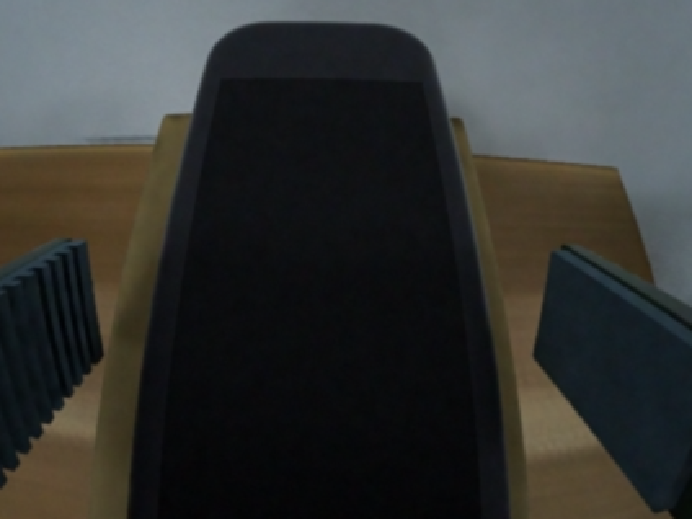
Input: pointing at the point at (350, 181): required horizontal and vertical move
Give it in centimetres. Digits only. Positive means right and up.
Output: (0.7, 2.1)
Input: How far sideways must you move the gripper to be aligned with the point at (594, 180)? Give it in centimetres. Digits only. Count right as positive.
Output: 20.6
Input: Determine the axial distance between the fingertips and the point at (594, 180). Give it in centimetres. Digits only.
Output: 22.8
Input: In the approach direction, what's the distance between the fingertips and the point at (350, 181)? Give it in centimetres. Digits only.
Output: 1.3
